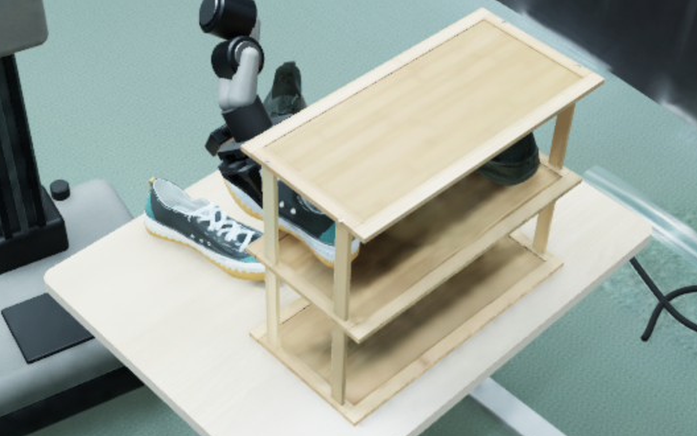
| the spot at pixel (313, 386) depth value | 1.76 meters |
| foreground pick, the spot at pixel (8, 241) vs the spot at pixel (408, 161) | the spot at pixel (408, 161) |
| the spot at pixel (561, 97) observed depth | 1.66 meters |
